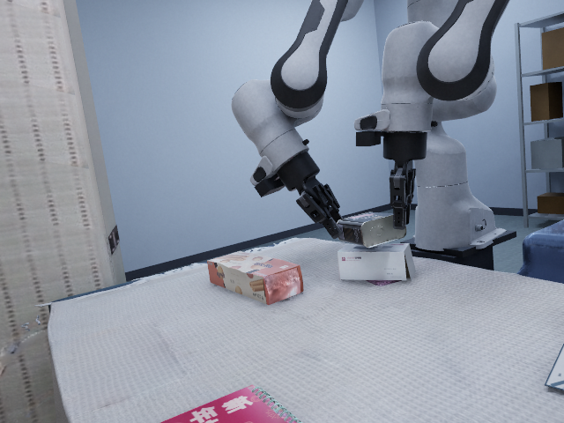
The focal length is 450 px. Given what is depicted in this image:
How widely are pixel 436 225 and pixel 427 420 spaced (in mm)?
611

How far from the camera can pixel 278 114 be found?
862 mm

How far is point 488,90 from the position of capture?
2.883 feet

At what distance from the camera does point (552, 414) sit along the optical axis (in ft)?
1.36

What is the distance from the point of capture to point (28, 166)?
3.362 feet

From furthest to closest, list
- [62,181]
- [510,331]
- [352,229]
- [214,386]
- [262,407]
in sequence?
[62,181]
[352,229]
[510,331]
[214,386]
[262,407]

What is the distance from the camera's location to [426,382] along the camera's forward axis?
19.53 inches

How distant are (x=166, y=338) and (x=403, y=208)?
1.491 ft

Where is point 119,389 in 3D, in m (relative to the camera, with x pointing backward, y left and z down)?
(-0.565, 0.206, 0.225)

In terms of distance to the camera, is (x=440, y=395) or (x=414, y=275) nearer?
(x=440, y=395)

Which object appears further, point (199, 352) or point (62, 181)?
point (62, 181)

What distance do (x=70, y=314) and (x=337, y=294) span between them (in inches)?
20.65

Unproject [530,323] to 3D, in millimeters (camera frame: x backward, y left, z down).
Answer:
(-598, -334, 151)

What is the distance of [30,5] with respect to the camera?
100.6cm

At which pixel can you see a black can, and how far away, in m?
[363,229], 0.793 m

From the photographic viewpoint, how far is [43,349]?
106.4 centimetres

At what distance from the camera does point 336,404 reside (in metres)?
0.47

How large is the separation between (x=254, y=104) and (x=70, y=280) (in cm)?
63.4

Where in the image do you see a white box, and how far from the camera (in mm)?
(390, 266), 826 mm
